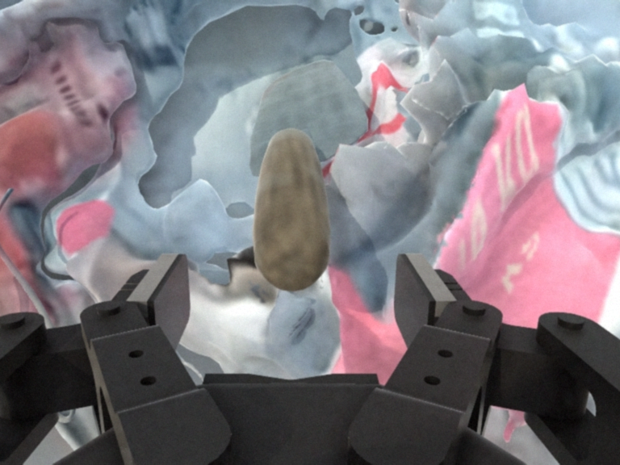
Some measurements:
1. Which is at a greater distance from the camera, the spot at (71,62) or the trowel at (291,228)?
spot at (71,62)
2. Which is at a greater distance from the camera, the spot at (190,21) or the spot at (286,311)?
spot at (190,21)
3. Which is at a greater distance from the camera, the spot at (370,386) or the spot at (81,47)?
spot at (81,47)
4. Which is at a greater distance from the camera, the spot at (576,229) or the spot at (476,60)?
spot at (576,229)
